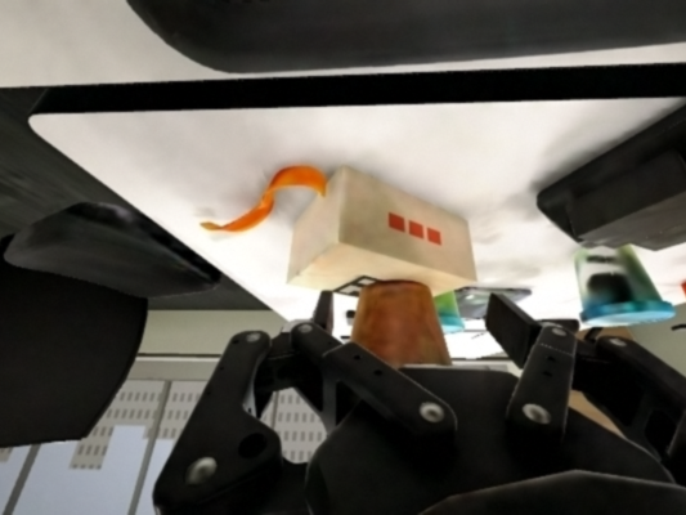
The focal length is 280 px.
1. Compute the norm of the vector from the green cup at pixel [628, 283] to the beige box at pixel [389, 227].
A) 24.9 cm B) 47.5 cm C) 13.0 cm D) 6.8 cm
A)
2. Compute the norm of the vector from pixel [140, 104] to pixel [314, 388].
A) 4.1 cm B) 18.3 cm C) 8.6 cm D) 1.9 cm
B)
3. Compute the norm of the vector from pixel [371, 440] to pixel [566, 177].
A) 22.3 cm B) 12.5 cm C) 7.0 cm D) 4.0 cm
A)
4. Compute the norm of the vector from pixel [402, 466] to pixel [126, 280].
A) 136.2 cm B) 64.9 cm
A)
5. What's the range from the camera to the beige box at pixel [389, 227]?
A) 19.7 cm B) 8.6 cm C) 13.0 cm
A)
